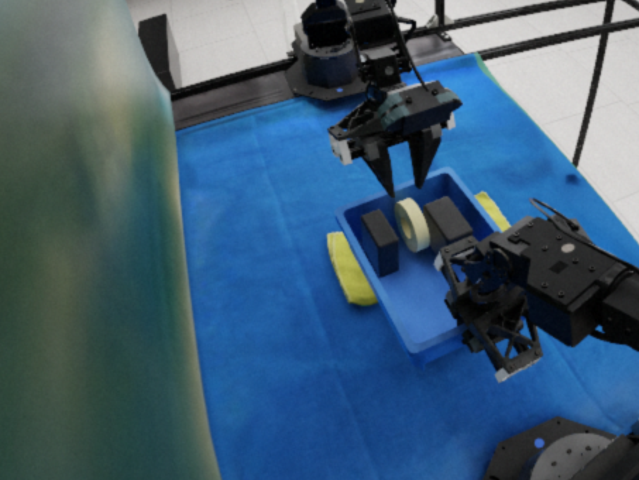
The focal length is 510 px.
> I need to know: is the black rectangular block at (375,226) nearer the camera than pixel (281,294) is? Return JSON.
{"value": true}
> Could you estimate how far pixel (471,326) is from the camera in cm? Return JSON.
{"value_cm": 47.9}
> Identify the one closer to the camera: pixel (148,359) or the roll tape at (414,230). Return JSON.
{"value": "pixel (148,359)"}
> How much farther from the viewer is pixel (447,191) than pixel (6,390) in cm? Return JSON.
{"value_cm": 46.2}
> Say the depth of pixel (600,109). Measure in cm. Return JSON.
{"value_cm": 205.3}
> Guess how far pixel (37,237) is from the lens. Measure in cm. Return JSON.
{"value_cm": 35.2}
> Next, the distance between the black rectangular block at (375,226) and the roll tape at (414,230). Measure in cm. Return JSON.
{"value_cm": 5.1}
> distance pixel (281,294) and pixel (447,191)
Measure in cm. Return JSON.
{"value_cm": 29.2}
